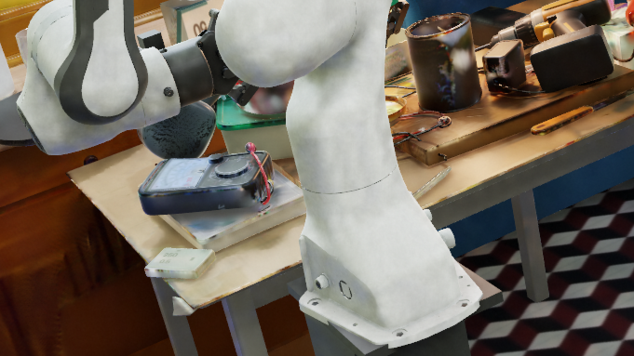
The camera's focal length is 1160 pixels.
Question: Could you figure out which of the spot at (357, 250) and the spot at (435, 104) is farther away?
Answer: The spot at (435, 104).

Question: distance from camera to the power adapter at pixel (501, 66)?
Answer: About 5.6 ft.

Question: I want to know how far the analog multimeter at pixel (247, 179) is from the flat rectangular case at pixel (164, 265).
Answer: About 0.5 ft.

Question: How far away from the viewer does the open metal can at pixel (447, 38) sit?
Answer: About 5.4 ft.

